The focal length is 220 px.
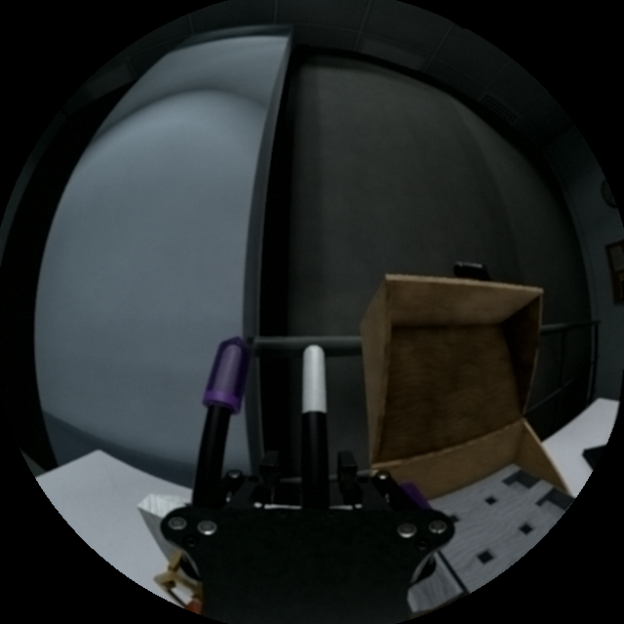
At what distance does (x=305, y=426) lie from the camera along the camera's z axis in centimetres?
12.4

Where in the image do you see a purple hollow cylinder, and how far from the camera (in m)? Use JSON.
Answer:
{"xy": [223, 390], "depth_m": 0.136}

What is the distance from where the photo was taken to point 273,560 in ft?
0.100

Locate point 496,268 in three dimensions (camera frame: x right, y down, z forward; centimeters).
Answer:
(74.3, -17.4, 66.7)

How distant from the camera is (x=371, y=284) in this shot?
1.914 feet

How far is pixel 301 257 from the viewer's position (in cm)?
57.8

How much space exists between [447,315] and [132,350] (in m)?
0.540

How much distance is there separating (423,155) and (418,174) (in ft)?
0.466

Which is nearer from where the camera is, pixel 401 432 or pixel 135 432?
pixel 401 432

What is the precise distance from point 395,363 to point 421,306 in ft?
0.210

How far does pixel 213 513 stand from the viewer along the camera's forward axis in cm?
4.6

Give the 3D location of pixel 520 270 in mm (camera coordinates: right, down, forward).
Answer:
(949, -189, 687)

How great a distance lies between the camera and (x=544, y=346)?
68.8 centimetres

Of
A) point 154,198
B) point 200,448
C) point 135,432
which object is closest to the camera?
point 200,448

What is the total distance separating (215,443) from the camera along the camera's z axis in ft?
0.368

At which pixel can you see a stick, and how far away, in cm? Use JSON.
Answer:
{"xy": [320, 495], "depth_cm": 9.1}

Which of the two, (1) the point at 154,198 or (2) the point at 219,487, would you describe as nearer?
(2) the point at 219,487

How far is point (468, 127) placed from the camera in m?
0.777

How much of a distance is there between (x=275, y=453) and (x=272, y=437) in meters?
0.603
